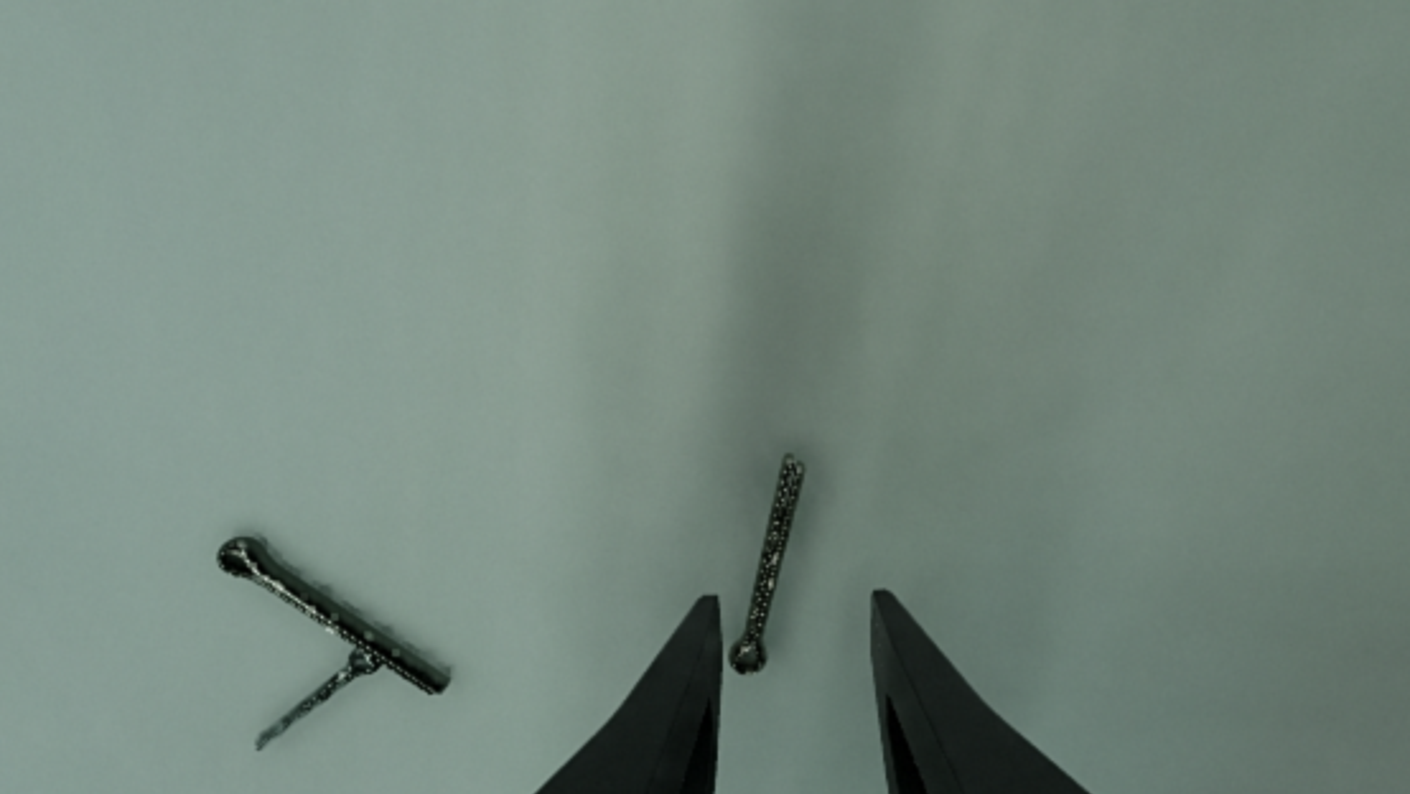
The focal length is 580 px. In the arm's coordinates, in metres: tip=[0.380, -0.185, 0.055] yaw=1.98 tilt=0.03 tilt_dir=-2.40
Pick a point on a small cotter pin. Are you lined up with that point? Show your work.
Small cotter pin: at (349, 673)
Going straight down, the gripper lands at: (793, 539)
Gap right in the image ≈ -0.099 m
Gap up in the image ≈ -0.031 m
Image right, in the arm's axes = (cos(yaw), sin(yaw)) = (cos(1.98), sin(1.98)) = (-0.398, 0.917)
Image up, in the arm's axes = (-sin(yaw), cos(yaw)) = (-0.917, -0.398)
Move = gap right × image right + gap up × image up = -0.099 × (-0.398, 0.917) + (-0.031) × (-0.917, -0.398) = (0.068, -0.078) m
New position = tip + move = (0.380, -0.185) + (0.068, -0.078) = (0.448, -0.263) m
Distance to move = √(0.068² + (-0.078)²) = 0.103 m
Lined up (within 0.02 m)? 0.103 ≥ 0.02, so no
